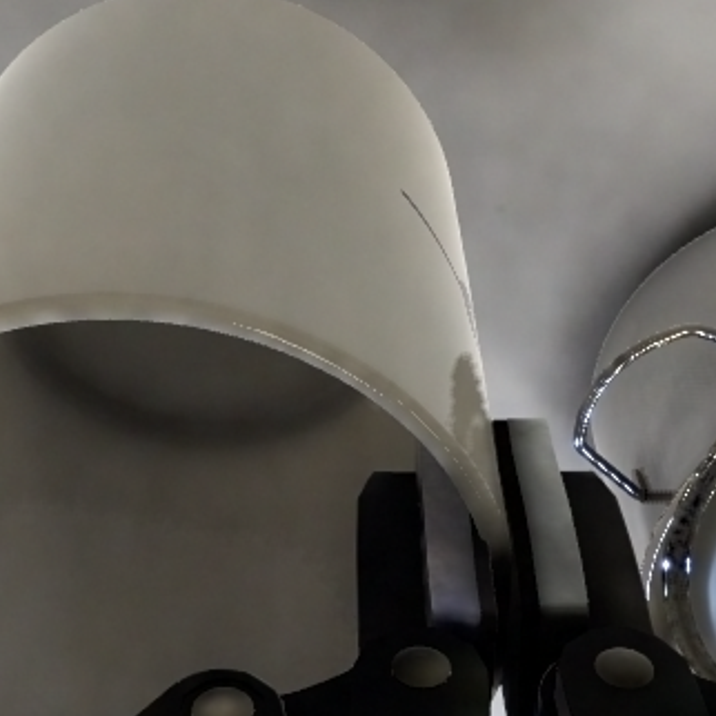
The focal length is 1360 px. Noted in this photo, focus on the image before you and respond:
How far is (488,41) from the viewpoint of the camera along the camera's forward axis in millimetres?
259

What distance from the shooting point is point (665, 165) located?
272 millimetres

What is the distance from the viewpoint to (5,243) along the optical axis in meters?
0.136

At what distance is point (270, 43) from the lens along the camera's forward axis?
187 millimetres

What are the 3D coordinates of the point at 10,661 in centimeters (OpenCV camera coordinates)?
(-4.7, 4.1, 18.2)

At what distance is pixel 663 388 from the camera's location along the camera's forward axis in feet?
0.829

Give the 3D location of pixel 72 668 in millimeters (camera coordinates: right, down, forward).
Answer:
(-40, 43, 187)

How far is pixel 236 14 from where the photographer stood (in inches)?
7.65

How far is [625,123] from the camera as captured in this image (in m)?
0.268

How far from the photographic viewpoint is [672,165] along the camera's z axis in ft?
0.894

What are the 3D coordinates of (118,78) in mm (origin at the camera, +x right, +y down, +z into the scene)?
(-30, -35, 172)

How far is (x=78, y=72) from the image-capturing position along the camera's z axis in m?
0.178
